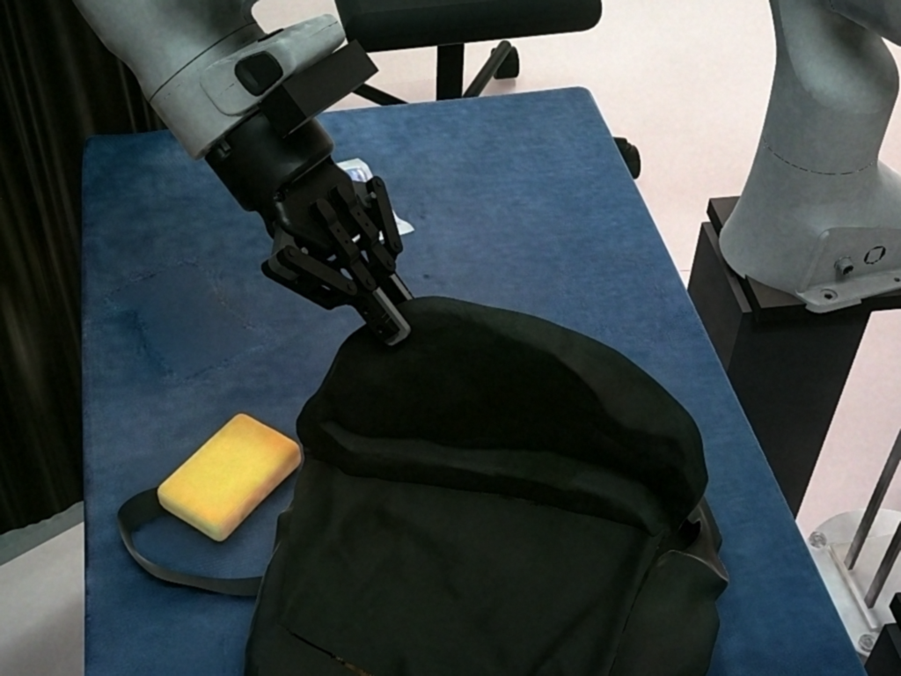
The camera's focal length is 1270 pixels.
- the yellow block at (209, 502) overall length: 11 centimetres.
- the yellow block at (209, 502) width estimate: 7 centimetres.
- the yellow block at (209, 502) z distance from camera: 105 centimetres.
